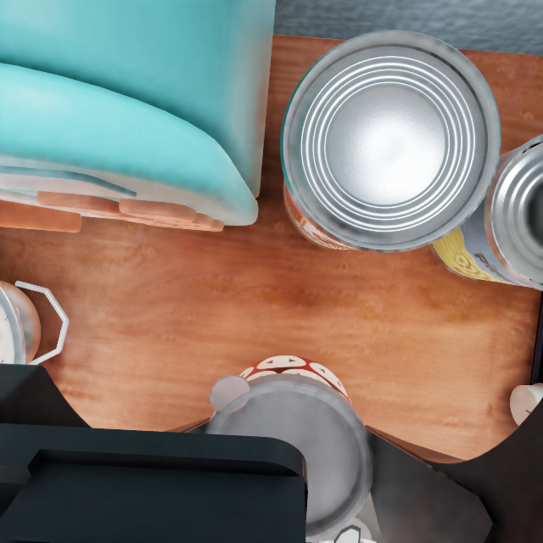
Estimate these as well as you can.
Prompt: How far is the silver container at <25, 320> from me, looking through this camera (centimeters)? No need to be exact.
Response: ~19 cm.

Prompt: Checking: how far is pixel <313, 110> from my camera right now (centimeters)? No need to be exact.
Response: ~11 cm.

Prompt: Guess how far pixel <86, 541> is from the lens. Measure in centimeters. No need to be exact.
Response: ~3 cm.

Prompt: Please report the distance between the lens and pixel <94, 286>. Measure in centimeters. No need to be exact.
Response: ~20 cm.

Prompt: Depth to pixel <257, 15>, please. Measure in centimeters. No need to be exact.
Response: ~10 cm.

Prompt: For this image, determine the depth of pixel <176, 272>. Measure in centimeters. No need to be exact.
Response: ~20 cm.

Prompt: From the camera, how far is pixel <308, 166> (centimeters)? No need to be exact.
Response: ~11 cm.

